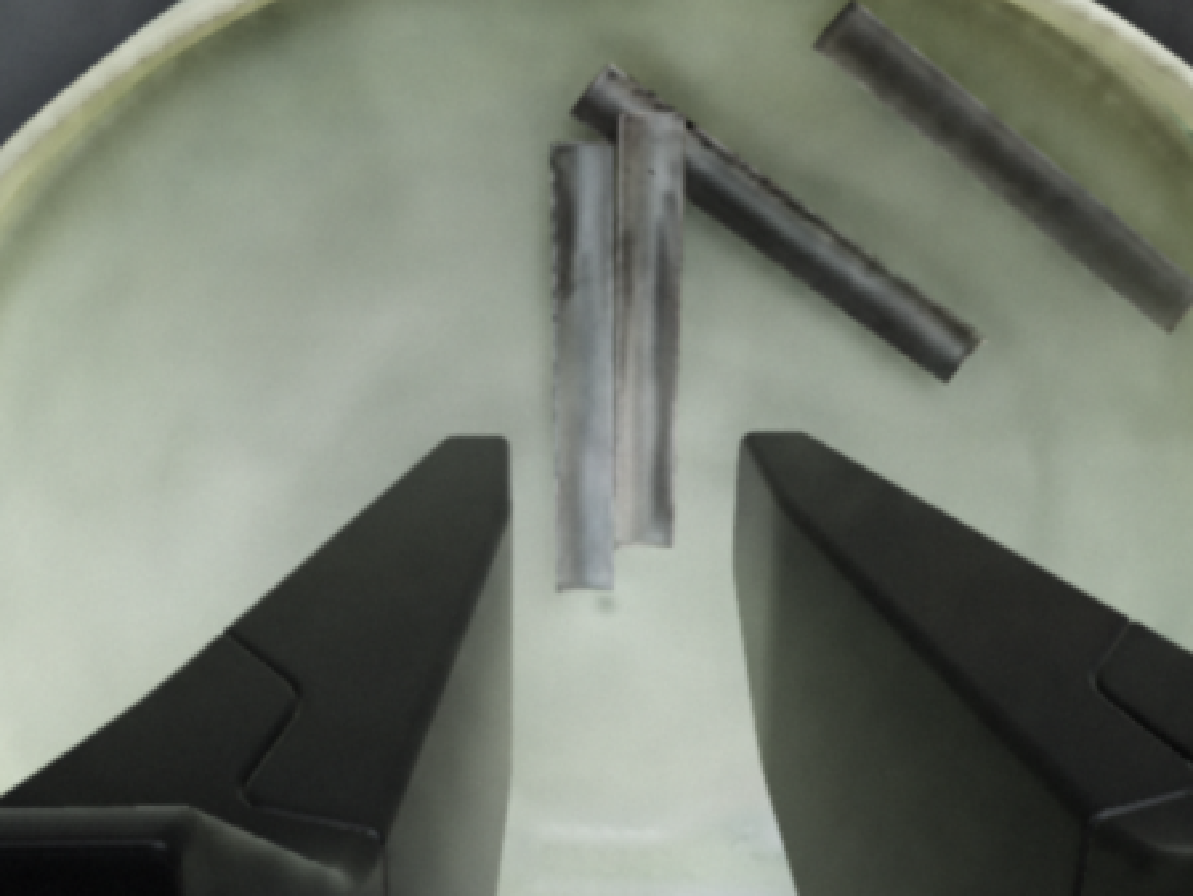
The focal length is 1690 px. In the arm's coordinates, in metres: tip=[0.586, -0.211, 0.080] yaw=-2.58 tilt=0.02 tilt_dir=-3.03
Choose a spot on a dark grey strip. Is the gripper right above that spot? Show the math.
Dark grey strip: at (939, 346)
Going straight down, the gripper lands at: (610, 451)
Gap right in the image ≈ 0.022 m
Gap up in the image ≈ 0.007 m
Image right, in the arm's axes = (cos(yaw), sin(yaw)) = (cos(-2.58), sin(-2.58)) = (-0.846, -0.533)
Image up, in the arm's axes = (-sin(yaw), cos(yaw)) = (0.533, -0.846)
Move = gap right * image right + gap up * image up = 0.022 * (-0.846, -0.533) + 0.007 * (0.533, -0.846) = (-0.015, -0.018) m
Goal = tip + move = (0.586, -0.211) + (-0.015, -0.018) = (0.571, -0.229) m
Distance to move = sqrt((-0.015)^2 + (-0.018)^2) = 0.023 m
Lined up (within 0.02 m)? 0.023 >= 0.02, so no
